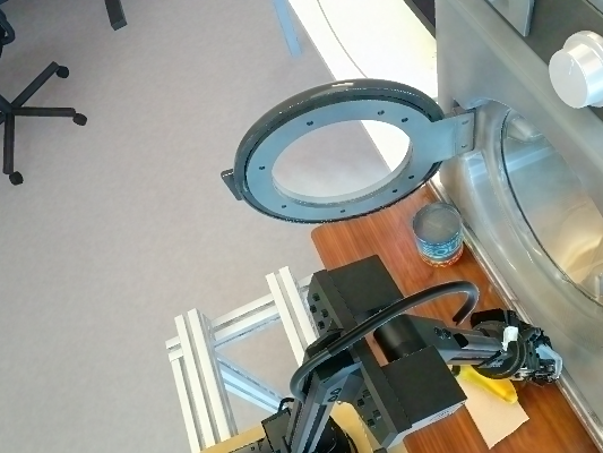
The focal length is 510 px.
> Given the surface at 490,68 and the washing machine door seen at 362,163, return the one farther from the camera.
The washing machine door seen at 362,163
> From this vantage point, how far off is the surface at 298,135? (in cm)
54.2 centimetres
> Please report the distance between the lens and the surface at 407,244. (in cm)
78.1 centimetres
